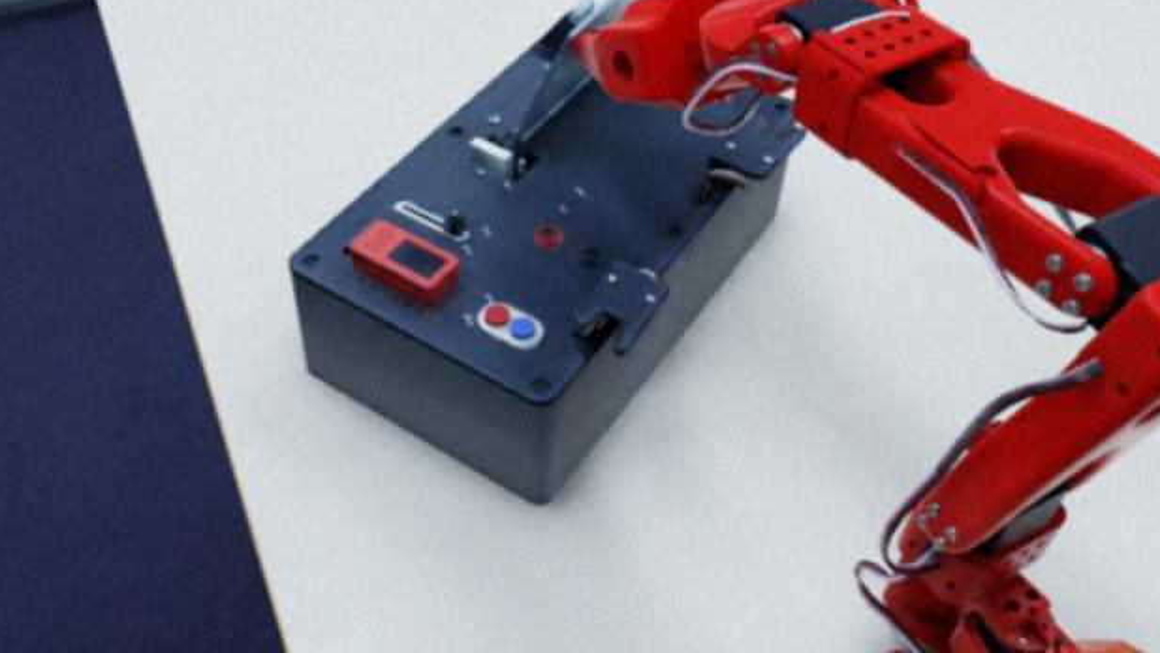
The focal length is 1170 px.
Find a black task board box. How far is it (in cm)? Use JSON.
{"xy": [632, 211], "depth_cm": 58.8}
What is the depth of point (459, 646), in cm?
51.9
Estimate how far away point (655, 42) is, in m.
0.475
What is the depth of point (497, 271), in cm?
56.0
